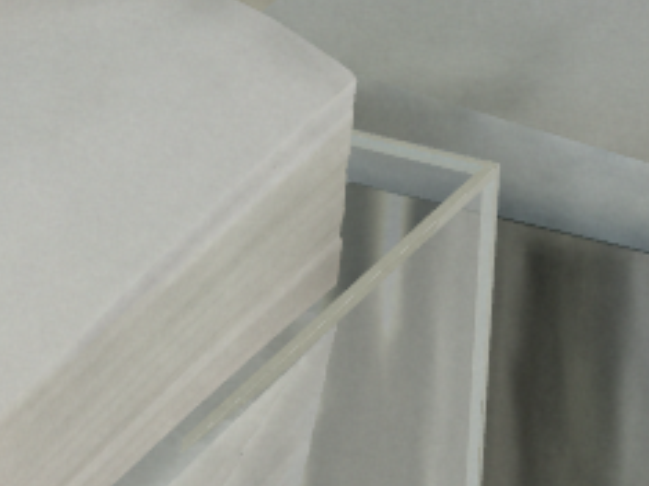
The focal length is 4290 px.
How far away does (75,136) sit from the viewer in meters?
0.700

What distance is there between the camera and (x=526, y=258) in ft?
2.910

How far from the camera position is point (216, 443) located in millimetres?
726

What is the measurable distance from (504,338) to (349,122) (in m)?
0.153

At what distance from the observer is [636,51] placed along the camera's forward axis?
3.010 feet

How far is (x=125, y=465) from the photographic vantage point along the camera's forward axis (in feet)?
2.279

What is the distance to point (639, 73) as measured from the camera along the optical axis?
0.908 m

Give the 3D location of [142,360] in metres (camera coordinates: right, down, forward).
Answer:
(-0.029, 0.019, 0.688)

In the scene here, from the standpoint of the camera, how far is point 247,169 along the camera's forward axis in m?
0.712

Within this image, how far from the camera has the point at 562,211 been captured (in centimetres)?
88.4

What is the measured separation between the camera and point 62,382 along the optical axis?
2.153 ft

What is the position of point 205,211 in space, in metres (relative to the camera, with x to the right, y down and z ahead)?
(-0.019, -0.005, 0.698)

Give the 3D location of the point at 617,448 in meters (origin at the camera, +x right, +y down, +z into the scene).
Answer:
(0.061, 0.043, 0.894)
